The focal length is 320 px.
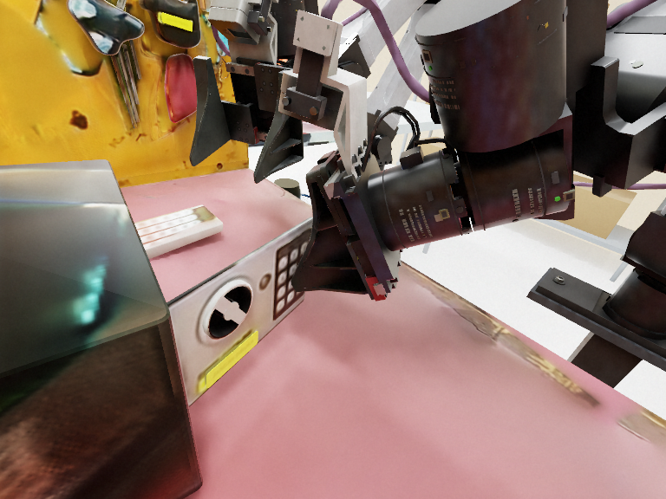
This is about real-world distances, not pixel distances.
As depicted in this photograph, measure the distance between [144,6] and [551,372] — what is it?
70.4 cm

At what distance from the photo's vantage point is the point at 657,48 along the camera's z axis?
0.528 ft

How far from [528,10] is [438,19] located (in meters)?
0.038

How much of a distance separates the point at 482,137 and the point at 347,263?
0.126 metres

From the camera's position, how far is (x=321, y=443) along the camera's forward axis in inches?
9.85

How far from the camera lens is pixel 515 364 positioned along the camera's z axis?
341 millimetres

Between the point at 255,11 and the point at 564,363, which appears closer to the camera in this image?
the point at 255,11

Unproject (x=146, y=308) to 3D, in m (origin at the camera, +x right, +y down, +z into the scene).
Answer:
(-0.081, 0.026, 0.138)

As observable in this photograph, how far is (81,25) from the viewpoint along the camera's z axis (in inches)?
16.44

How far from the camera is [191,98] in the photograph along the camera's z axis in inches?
21.80

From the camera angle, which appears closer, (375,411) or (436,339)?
(375,411)

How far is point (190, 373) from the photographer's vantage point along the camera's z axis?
0.213 metres

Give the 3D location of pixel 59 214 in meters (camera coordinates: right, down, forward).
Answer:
(-0.166, -0.021, 0.192)

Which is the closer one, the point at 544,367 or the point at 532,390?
the point at 532,390

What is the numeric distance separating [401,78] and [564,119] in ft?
1.496

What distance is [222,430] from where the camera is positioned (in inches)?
9.80

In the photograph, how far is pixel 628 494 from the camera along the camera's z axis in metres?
0.246
